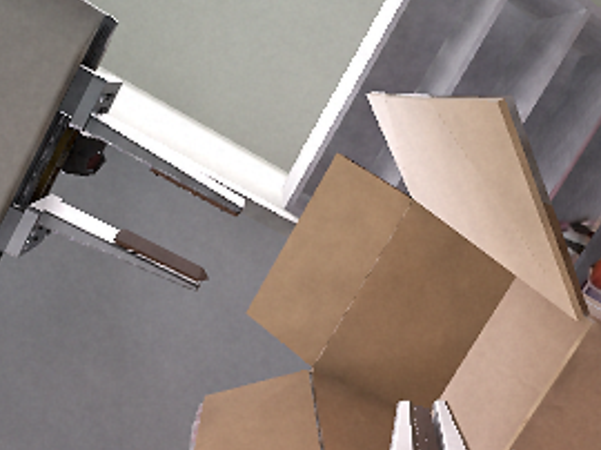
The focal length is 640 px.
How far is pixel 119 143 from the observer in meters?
0.33

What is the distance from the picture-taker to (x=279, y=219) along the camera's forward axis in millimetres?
1529

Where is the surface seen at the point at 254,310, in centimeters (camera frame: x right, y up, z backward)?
(-3.2, -6.2, -46.8)

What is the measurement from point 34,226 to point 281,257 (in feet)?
0.57

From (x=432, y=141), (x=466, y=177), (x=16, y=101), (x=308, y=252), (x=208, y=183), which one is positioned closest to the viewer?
(x=466, y=177)

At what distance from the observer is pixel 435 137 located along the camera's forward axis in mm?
256

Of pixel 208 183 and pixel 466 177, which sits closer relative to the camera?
pixel 466 177

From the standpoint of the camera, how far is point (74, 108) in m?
0.32

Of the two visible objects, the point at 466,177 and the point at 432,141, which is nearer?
the point at 466,177

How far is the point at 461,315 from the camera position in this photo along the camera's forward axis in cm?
43.1

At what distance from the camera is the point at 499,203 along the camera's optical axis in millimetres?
207

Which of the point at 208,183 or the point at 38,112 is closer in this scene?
the point at 38,112

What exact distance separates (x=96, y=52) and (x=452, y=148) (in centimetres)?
18.1

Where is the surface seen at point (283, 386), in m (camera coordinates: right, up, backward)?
(-0.010, -0.106, -0.416)

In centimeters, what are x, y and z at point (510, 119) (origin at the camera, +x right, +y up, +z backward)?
(5.7, 2.9, -16.8)

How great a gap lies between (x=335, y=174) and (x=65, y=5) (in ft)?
0.65

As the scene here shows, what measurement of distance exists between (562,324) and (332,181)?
26.6 centimetres

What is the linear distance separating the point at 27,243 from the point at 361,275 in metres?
0.20

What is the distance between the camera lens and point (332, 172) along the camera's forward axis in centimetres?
45.1

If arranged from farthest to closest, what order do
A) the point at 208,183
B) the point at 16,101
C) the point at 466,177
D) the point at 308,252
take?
the point at 308,252 → the point at 208,183 → the point at 16,101 → the point at 466,177

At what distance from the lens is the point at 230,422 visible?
0.39 meters

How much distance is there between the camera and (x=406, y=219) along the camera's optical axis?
416mm

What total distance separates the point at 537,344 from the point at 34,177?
250mm
